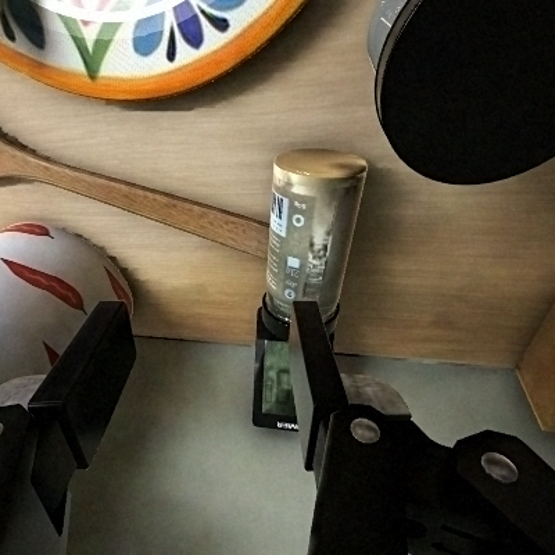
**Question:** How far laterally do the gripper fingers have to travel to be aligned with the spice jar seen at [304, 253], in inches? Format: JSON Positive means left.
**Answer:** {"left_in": -1.6}

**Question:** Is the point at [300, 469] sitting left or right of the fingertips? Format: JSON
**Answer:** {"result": "right"}

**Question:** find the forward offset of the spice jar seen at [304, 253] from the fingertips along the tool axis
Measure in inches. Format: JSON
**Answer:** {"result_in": 3.2}

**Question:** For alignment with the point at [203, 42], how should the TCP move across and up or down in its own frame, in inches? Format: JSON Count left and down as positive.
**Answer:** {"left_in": 0.4, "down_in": -3.1}

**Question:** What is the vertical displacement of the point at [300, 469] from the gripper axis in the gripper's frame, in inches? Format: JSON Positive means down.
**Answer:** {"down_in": 6.8}

